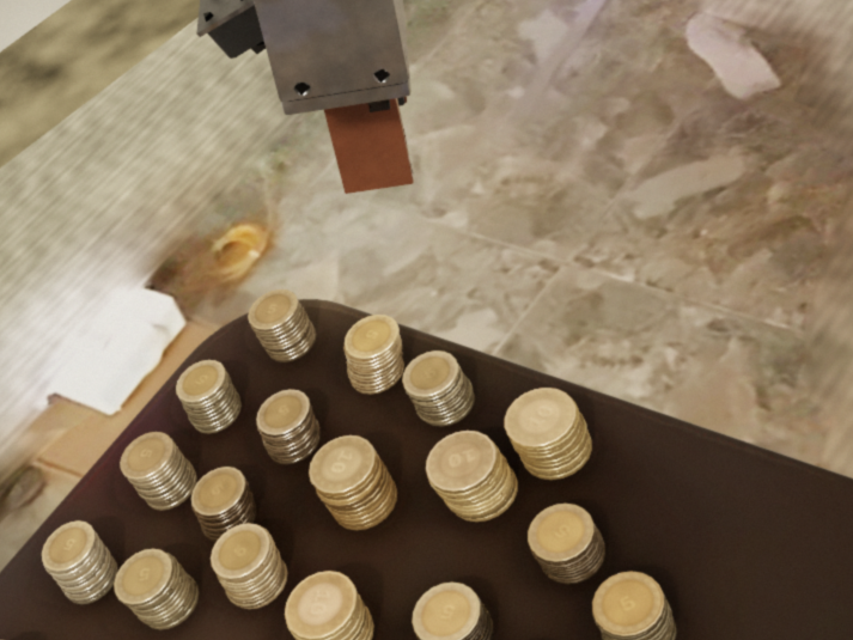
<question>Determine the physical width of the stacked coin at (633, 609).</question>
<answer>roughly 0.9 inches</answer>
<question>how far away is the stacked coin at (633, 609) from the camera in this shot</question>
<answer>roughly 20.0 inches</answer>
